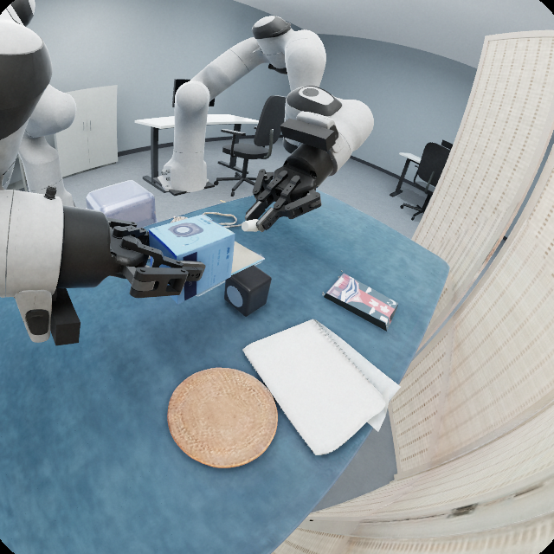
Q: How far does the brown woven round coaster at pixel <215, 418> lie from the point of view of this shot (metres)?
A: The brown woven round coaster at pixel <215, 418> has a depth from the camera of 0.317 m.
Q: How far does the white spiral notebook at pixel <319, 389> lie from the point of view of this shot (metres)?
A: The white spiral notebook at pixel <319, 389> has a depth from the camera of 0.368 m.
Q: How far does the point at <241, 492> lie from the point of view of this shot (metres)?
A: The point at <241, 492> has a depth from the camera of 0.248 m.
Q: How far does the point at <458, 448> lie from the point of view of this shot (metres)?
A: The point at <458, 448> has a depth from the camera of 0.590 m.
